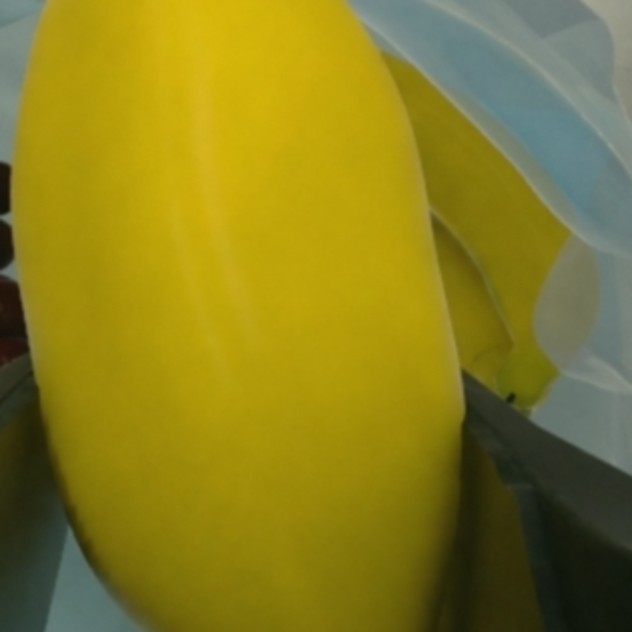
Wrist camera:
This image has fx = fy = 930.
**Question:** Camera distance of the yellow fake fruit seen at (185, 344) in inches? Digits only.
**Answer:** 3.9

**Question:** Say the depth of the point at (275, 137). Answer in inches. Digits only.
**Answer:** 4.2

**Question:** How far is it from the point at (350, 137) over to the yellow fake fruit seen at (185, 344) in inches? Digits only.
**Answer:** 1.3

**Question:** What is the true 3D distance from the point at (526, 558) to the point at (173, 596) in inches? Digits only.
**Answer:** 1.5

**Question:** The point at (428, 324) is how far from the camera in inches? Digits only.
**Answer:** 4.3

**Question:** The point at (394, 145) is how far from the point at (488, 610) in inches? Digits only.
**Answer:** 2.2

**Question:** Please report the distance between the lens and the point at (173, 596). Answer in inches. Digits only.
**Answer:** 4.0

